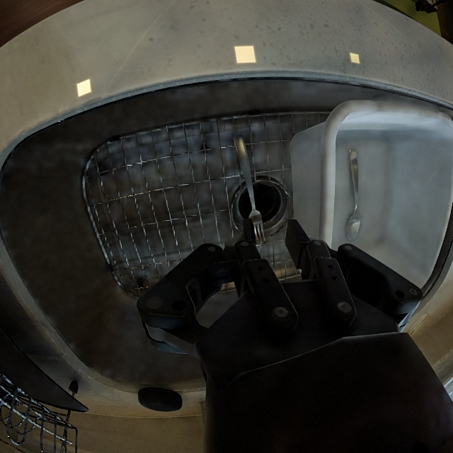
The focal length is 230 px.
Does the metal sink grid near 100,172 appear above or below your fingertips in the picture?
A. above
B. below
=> A. above
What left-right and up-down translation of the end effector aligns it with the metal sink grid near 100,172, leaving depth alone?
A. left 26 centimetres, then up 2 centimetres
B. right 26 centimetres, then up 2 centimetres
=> A. left 26 centimetres, then up 2 centimetres
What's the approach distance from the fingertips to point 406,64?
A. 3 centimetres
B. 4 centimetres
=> B. 4 centimetres
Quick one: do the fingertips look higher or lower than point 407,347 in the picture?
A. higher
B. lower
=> A. higher
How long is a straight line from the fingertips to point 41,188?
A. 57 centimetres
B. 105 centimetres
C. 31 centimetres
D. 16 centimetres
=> C. 31 centimetres
